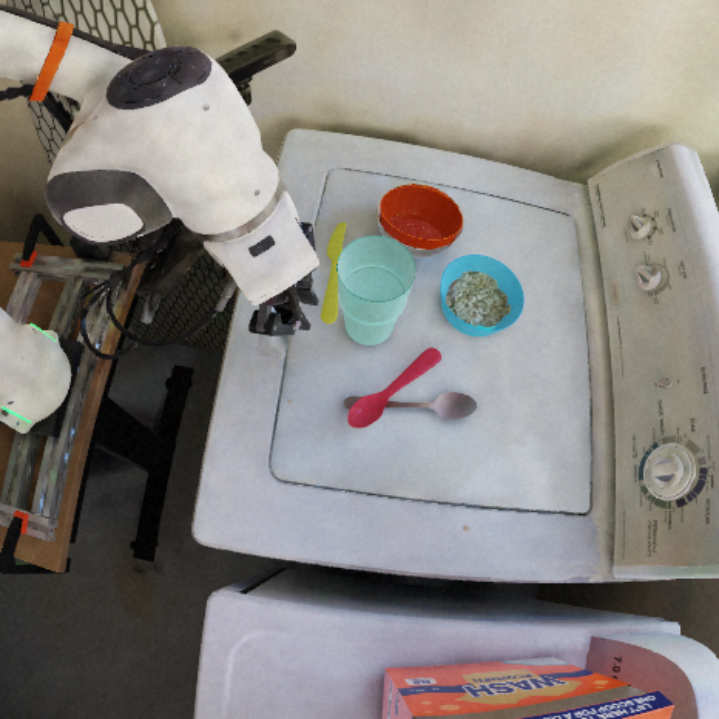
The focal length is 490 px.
pixel x=65, y=604 distance from viewpoint: 1242 millimeters.
the green cup @ x=366, y=307 → pixel x=445, y=158 length: 430 millimeters.
farthest of the green cup @ x=366, y=307 and the yellow utensil @ x=329, y=312: The yellow utensil.
